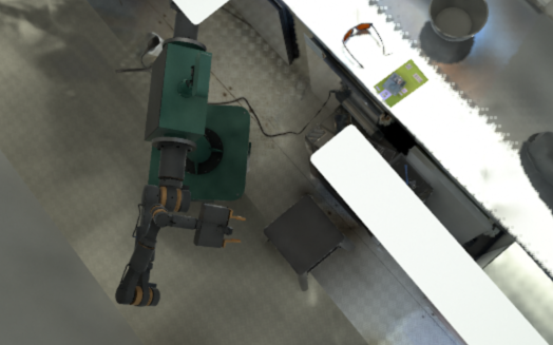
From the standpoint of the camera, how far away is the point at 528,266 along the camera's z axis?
2.290m

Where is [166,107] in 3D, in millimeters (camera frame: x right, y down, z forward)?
(-394, -233, 2274)

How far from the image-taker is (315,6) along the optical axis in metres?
2.598

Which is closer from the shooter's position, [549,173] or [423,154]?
[549,173]

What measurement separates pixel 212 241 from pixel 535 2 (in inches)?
64.01

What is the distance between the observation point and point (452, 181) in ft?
8.151

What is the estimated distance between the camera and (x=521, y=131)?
2.410 meters

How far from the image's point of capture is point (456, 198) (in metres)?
2.473

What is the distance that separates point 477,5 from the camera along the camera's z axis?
247.4cm

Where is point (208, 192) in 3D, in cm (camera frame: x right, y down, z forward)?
(-34.4, 10.2, 320.2)

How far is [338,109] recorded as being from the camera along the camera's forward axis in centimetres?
273.3

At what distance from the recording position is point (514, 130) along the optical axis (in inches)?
94.99

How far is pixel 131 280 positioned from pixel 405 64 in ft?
4.364

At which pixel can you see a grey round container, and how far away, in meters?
(460,6), 2.532 meters

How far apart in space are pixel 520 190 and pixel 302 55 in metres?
1.247

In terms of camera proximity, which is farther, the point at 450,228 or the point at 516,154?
the point at 450,228

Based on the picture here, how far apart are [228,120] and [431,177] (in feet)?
3.830

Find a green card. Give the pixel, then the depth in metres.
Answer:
[412,77], 2.492 metres

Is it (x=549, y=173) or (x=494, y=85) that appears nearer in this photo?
(x=549, y=173)
